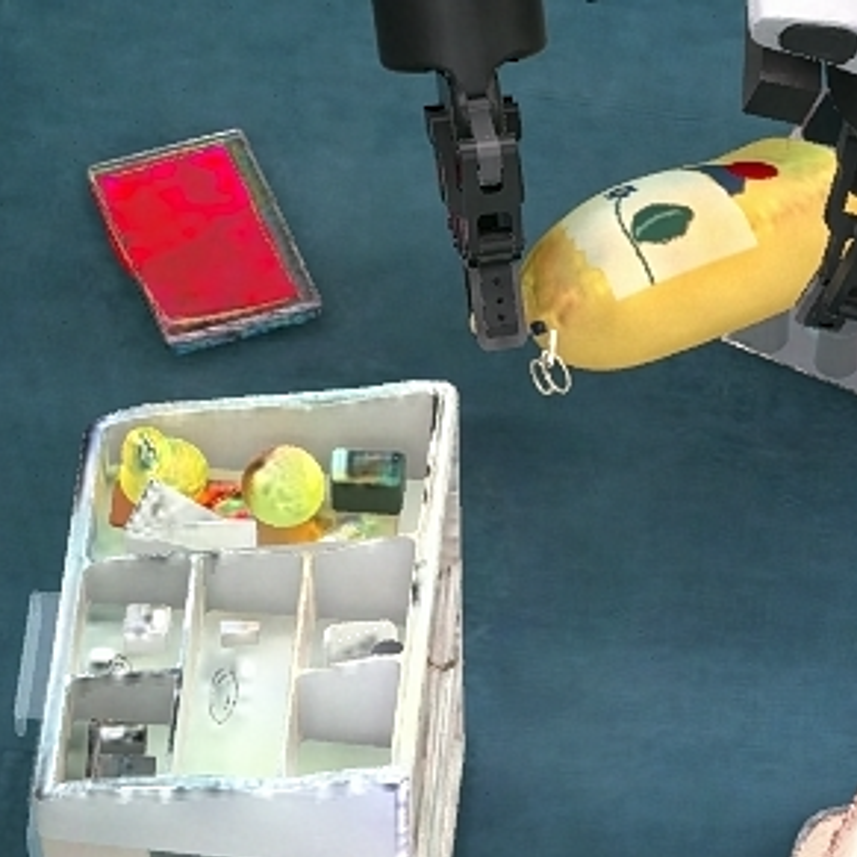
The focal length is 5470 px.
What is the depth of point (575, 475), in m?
2.596
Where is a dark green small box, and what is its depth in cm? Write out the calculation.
Pixel: (375, 478)
Edges: (329, 482), (405, 482)
Span in pixels = 405 − 329 = 76 px
True span ≈ 3.2 cm
Distance from the camera = focal length × true span / span in pixels = 5470 × 3.2 / 76 = 230.3 cm
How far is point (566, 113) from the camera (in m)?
2.753
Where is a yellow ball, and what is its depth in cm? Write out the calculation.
Pixel: (284, 502)
Edges: (241, 485), (323, 485)
Span in pixels = 323 − 241 = 82 px
True span ≈ 3.4 cm
Distance from the camera = focal length × true span / span in pixels = 5470 × 3.4 / 82 = 226.8 cm
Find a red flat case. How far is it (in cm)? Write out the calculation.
Pixel: (198, 269)
Edges: (130, 275), (279, 208)
Span in pixels = √((279 − 130)² + (275 − 208)²) = 163 px
True span ≈ 8.3 cm
Distance from the camera = focal length × true span / span in pixels = 5470 × 8.3 / 163 = 278.5 cm
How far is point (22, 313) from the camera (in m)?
2.636
